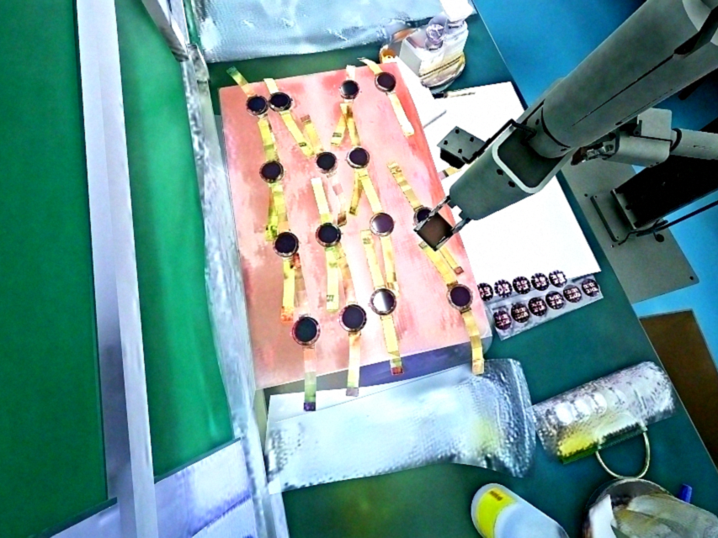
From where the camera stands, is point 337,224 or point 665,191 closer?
point 337,224

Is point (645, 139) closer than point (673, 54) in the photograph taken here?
No

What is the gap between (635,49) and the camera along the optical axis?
12.8 centimetres

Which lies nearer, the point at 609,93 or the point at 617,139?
the point at 609,93

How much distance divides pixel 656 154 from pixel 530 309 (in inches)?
12.43

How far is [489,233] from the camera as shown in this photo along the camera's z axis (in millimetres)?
572

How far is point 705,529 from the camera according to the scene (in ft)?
1.172

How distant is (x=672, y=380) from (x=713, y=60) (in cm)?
100.6

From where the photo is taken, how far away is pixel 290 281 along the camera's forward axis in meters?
0.476

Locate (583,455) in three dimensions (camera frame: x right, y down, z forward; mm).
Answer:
(331, 274, 456)

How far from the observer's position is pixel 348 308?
457 mm

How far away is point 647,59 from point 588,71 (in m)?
0.028

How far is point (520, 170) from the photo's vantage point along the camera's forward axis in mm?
203

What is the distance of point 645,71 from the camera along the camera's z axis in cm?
12.9

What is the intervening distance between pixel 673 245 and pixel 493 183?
1.184 metres

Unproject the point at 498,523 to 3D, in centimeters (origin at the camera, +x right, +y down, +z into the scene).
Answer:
(16.7, 30.4, 37.7)

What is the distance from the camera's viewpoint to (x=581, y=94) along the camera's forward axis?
157mm
